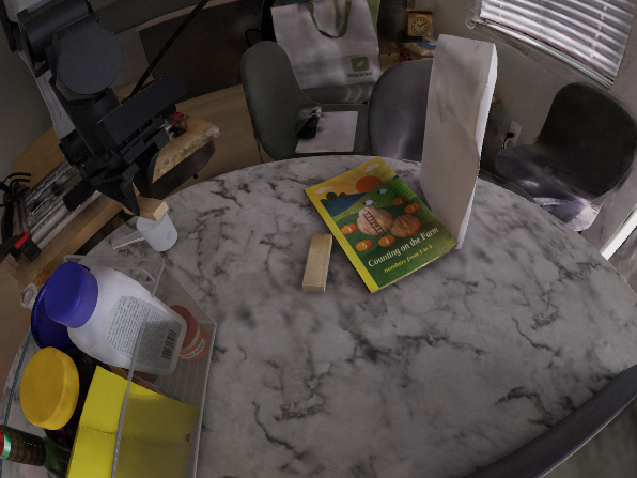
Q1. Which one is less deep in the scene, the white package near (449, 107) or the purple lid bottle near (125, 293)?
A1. The purple lid bottle.

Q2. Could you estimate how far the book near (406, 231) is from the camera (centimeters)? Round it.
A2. 37 centimeters.

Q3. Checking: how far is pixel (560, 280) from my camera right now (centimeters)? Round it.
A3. 31 centimeters.

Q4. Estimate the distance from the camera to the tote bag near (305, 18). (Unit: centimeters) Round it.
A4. 106 centimeters.

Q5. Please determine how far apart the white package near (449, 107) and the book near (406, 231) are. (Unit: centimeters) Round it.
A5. 16 centimeters.

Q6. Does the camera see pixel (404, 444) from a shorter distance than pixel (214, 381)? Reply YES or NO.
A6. YES.

